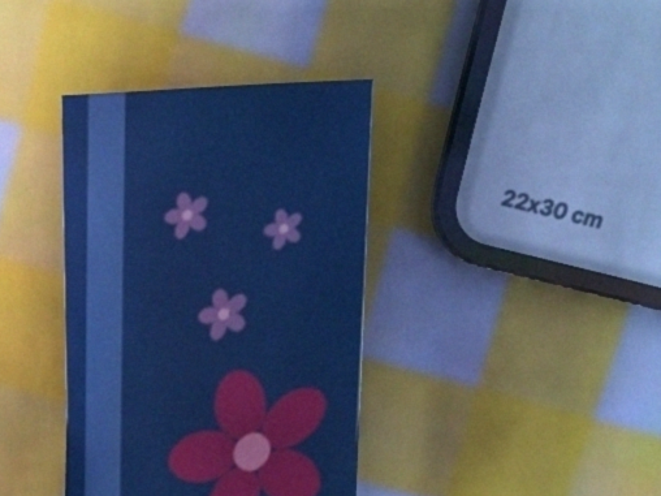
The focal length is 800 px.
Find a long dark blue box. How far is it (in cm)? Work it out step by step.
Position in the image: (155, 259)
Edge pixels: (65, 352), (361, 352)
Apparent size = 361 - 65 = 296 px
Real size: about 5.0 cm
Distance from the camera = focal length * real size / apparent size = 800 * 5.0 / 296 = 13.5 cm
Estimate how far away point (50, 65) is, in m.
0.167
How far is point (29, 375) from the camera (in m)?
0.173
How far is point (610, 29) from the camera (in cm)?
16.3
